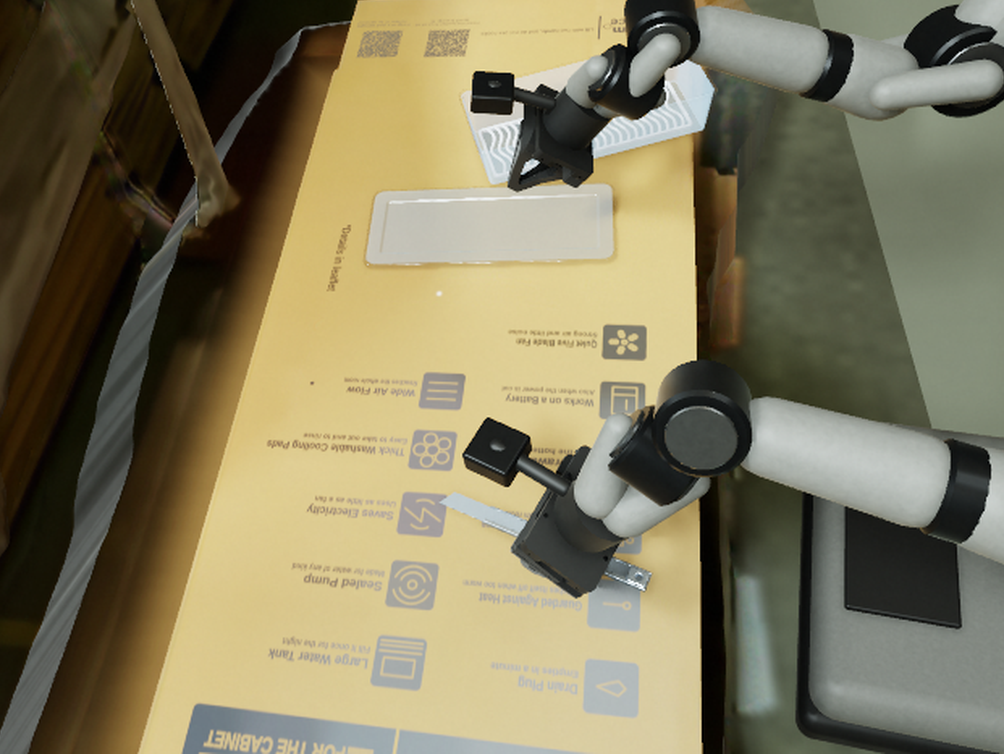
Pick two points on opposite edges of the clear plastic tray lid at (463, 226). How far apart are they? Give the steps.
Actual size ≈ 28.9 cm
Opposite edges: (367, 228), (615, 223)
Size in the image = √((615 − 367)² + (228 − 223)²) = 248 px
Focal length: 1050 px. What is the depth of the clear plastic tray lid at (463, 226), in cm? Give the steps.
Depth = focal length × actual size ÷ size in the image = 1050 × 28.9 ÷ 248 = 122.4 cm
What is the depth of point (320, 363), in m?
1.14
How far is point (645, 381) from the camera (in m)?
1.06
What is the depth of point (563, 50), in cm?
139.1
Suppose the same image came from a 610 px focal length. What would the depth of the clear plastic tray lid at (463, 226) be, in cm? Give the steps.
Depth = focal length × actual size ÷ size in the image = 610 × 28.9 ÷ 248 = 71.1 cm
